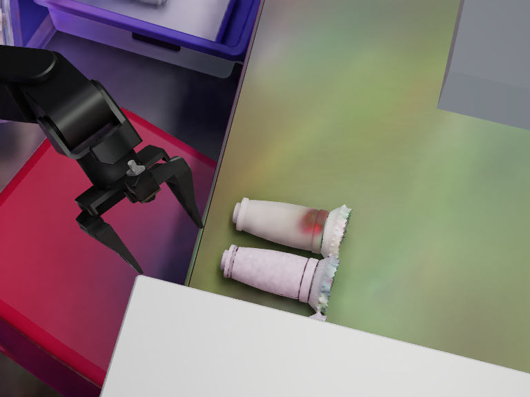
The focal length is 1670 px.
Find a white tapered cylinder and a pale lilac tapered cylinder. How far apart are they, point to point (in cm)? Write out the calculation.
White tapered cylinder: pixel (294, 222), depth ≈ 184.9 cm
Pale lilac tapered cylinder: pixel (267, 273), depth ≈ 182.5 cm
Gap in the image plane ≈ 6.3 cm
Depth gap = 184.9 - 182.5 = 2.4 cm
Total distance = √(gap in the image plane² + depth gap²) = √(6.3² + 2.4²) = 6.7 cm
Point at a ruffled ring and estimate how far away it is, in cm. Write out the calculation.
Pixel: (316, 290)
Opposite edges: (315, 310), (329, 256)
Span in the image = √((329 - 315)² + (310 - 256)²) = 56 px
Real span ≈ 6.2 cm
Distance from the camera = focal length × real span / span in the image = 1670 × 6.2 / 56 = 184.9 cm
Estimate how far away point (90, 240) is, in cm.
214.1
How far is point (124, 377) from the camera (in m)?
1.327
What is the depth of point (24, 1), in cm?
282.0
